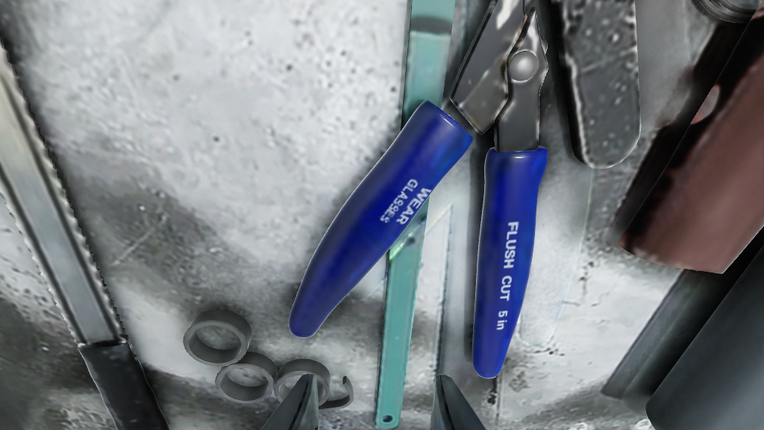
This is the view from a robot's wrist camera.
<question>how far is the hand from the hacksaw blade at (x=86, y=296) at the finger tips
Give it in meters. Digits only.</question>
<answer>0.105</answer>
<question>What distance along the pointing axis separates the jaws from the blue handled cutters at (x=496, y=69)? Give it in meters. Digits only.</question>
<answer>0.037</answer>
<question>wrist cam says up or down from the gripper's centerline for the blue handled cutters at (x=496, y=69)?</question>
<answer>up</answer>
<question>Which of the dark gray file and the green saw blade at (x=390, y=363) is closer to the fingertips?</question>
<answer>green saw blade</answer>
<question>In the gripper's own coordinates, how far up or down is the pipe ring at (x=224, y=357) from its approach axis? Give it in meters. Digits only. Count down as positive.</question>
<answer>0.023</answer>
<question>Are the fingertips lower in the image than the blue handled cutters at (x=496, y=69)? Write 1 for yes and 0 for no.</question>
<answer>1</answer>
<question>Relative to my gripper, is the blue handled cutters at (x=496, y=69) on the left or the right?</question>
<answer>right</answer>
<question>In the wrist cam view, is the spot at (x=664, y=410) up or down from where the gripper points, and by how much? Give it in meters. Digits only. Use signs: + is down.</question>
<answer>0.049</answer>
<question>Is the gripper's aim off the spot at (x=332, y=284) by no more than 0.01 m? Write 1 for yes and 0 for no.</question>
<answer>0</answer>
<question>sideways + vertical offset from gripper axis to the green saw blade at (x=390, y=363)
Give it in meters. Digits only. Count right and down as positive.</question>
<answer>0.006, 0.031</answer>
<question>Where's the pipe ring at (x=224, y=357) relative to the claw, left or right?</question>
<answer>left</answer>
